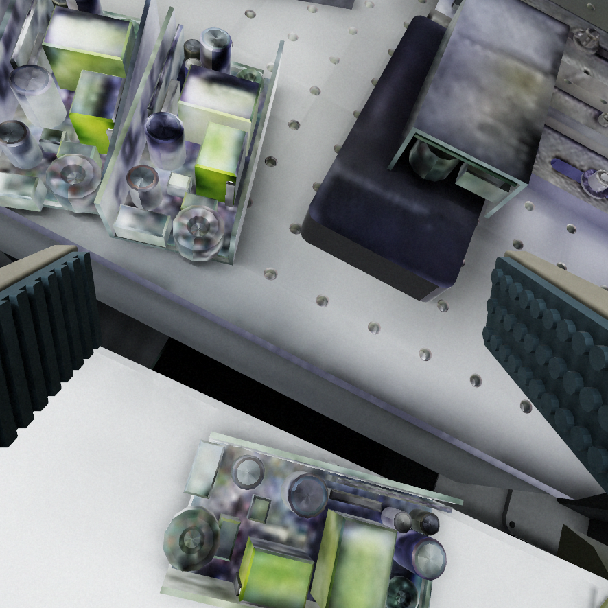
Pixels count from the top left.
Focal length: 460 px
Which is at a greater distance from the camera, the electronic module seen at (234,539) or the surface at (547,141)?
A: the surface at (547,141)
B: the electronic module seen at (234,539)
A: the surface at (547,141)
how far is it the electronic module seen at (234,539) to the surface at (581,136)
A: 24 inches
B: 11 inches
B: 11 inches
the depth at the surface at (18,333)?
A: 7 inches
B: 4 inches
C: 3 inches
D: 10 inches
C: 3 inches
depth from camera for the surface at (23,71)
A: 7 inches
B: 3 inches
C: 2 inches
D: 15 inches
A: 7 inches
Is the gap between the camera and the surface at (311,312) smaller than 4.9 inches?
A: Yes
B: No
B: No
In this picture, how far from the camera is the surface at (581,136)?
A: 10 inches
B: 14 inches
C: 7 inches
A: 10 inches
